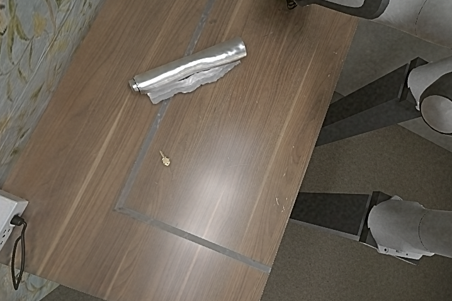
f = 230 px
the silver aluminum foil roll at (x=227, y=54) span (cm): 33
